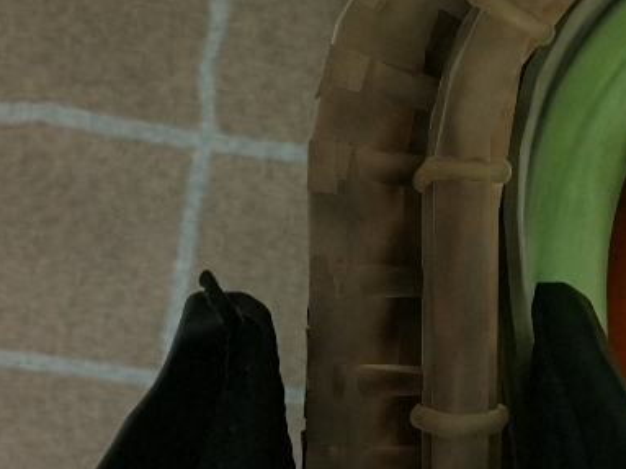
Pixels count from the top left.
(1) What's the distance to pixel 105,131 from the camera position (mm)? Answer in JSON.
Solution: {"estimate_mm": 214}
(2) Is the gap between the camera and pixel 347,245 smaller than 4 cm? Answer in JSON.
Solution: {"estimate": false}
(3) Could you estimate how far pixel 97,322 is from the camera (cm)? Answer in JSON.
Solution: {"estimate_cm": 21.6}
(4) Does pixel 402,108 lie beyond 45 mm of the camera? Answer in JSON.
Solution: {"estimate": true}
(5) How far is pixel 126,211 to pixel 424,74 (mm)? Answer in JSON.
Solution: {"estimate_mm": 128}
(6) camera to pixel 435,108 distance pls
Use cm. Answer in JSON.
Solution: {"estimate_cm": 9.2}
